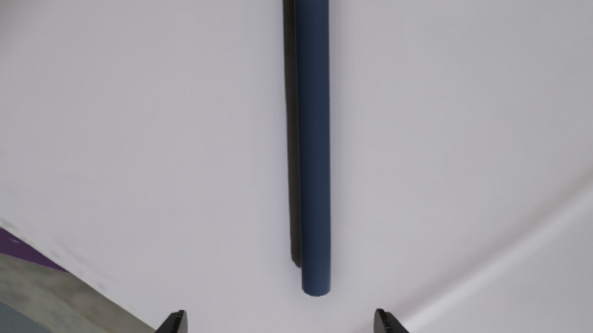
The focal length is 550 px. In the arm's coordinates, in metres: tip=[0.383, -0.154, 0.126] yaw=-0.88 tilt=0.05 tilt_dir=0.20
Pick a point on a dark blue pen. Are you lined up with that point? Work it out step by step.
Dark blue pen: pixel (314, 7)
Where the gripper would land: (272, 192)
Error right in the picture ≈ 0.011 m
Error up in the picture ≈ 0.052 m
Picture right, in the arm's axes = (cos(yaw), sin(yaw)) = (cos(-0.88), sin(-0.88)) = (0.637, -0.771)
Picture up, in the arm's axes = (-sin(yaw), cos(yaw)) = (0.771, 0.637)
Move = error right * picture right + error up * picture up = 0.011 * (0.637, -0.771) + 0.052 * (0.771, 0.637) = (0.047, 0.025) m
Goal = tip + move = (0.383, -0.154) + (0.047, 0.025) = (0.430, -0.129) m
Distance to move = sqrt(0.047^2 + 0.025^2) = 0.053 m
Lined up (within 0.02 m)? 0.053 >= 0.02, so no
